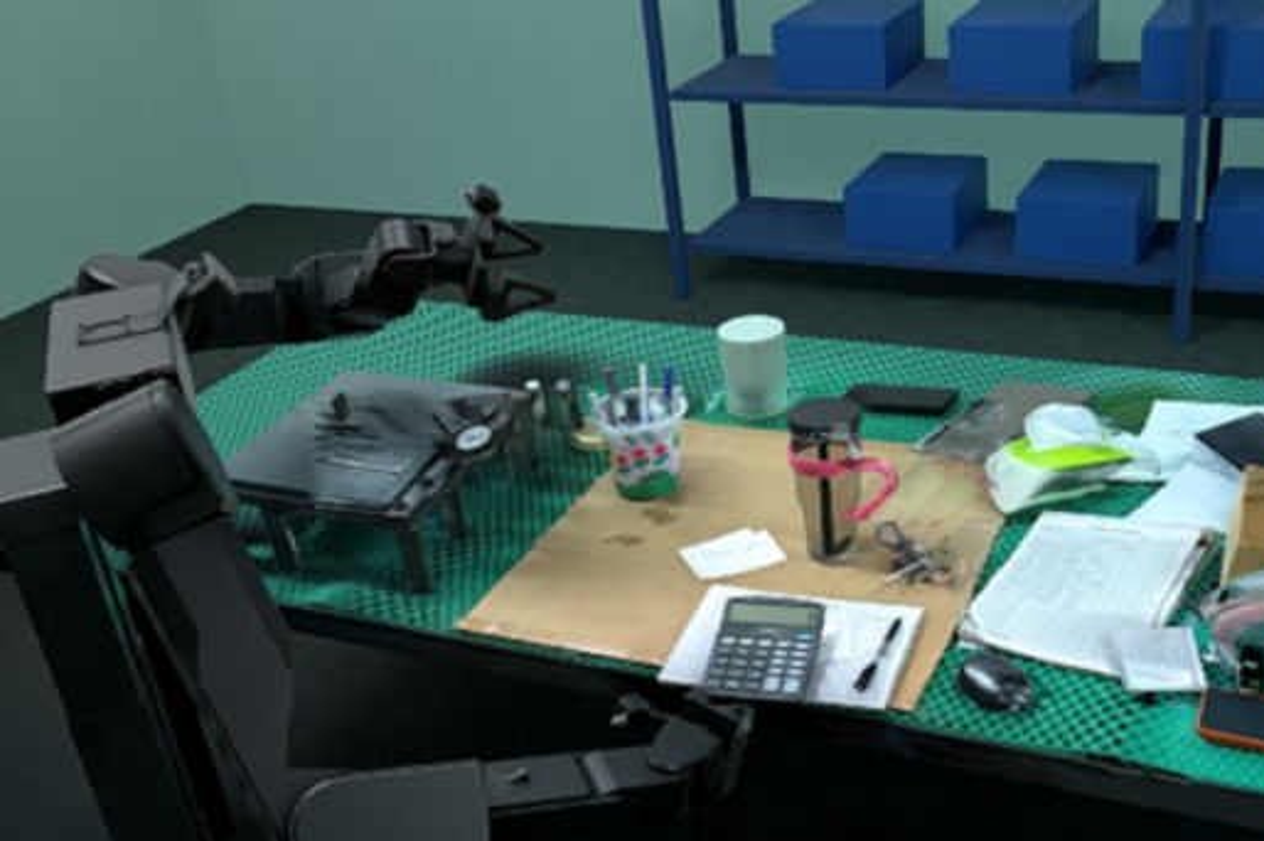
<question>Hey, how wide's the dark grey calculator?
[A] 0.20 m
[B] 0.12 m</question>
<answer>B</answer>
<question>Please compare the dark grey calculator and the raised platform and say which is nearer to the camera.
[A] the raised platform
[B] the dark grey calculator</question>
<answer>B</answer>
